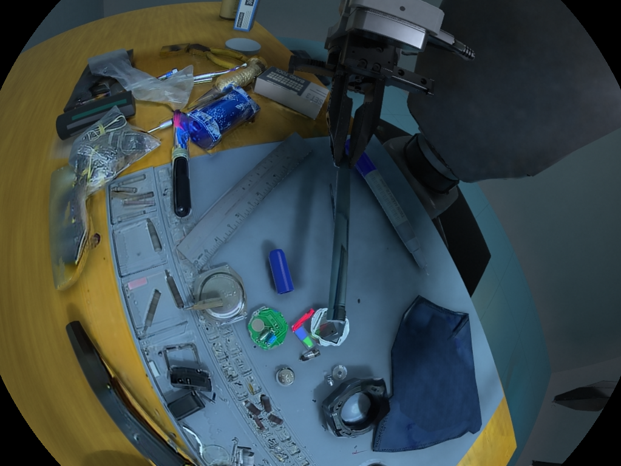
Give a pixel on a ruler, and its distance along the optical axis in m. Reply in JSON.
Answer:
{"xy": [207, 235], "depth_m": 0.145}

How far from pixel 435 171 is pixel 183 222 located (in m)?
0.285

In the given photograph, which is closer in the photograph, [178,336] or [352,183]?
[178,336]

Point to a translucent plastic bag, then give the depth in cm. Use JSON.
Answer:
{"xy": [62, 216], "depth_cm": 9.8}

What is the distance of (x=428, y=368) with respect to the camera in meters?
0.159

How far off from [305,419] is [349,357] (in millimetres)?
54

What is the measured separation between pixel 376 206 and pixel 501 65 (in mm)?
177

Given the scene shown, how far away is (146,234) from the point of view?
13.1 centimetres

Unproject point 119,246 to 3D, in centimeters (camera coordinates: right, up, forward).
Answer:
(-12.7, -0.9, 12.1)

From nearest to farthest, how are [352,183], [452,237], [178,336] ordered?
[178,336]
[352,183]
[452,237]

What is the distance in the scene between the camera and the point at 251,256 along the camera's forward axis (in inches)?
6.08

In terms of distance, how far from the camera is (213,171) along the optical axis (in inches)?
6.71

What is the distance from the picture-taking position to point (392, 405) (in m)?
0.137

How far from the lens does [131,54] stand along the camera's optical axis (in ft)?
0.590

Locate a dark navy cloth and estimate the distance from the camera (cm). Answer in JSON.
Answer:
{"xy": [448, 394], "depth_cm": 15.4}

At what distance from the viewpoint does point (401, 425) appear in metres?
0.130

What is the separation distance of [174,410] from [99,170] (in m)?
0.165

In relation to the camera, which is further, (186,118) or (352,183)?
(352,183)

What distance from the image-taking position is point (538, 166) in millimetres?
135

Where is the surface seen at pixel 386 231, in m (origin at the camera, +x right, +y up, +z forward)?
(0.070, 0.002, 0.207)
